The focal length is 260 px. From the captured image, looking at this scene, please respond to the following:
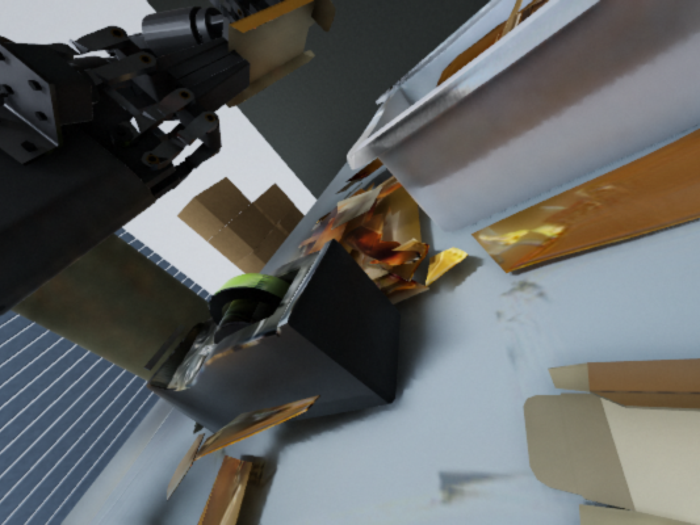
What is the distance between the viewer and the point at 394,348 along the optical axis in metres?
0.134

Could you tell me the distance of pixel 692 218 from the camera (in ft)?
0.278

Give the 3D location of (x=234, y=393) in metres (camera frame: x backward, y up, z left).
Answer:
(-0.141, -0.069, 0.059)

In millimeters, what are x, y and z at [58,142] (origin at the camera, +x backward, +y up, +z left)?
(-142, 60, 145)

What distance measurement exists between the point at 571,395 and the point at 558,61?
0.137m

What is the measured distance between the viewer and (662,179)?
0.102m

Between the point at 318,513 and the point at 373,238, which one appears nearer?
the point at 318,513

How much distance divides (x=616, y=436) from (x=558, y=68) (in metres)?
0.143

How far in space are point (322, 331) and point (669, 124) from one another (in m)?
0.190

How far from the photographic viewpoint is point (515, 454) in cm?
7.6

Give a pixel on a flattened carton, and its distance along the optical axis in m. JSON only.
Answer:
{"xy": [627, 205], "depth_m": 0.104}

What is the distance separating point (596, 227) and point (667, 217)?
2.1 centimetres

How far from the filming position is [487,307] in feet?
0.390

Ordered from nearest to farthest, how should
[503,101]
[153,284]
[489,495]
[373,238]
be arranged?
[489,495] < [503,101] < [373,238] < [153,284]

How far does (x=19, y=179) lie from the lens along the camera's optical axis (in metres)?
0.138

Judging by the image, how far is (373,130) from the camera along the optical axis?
18.3 cm

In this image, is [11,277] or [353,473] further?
[11,277]

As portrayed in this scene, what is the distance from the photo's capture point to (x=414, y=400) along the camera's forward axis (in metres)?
0.111
